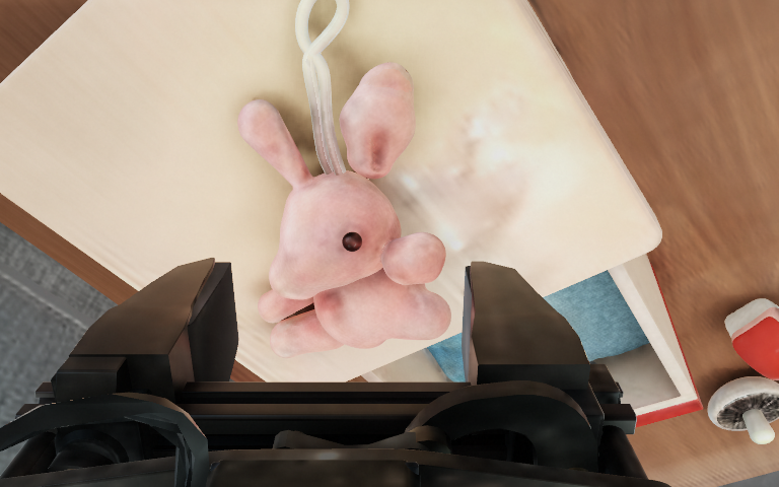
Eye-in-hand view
Euclidean distance to the pink plush toy at (373,302) from fingertips (millimeters) ... 41
jaws-to-spot at pixel (717,76) translation (millimeters; positive means right and up and forward) ... +148, +28, +152
lateral correction for the spot at pixel (2,273) ... left
fingertips → the spot at pixel (375,53) (millimeters) ... 63
approach-axis distance from fingertips to the spot at pixel (2,273) (millimeters) ... 175
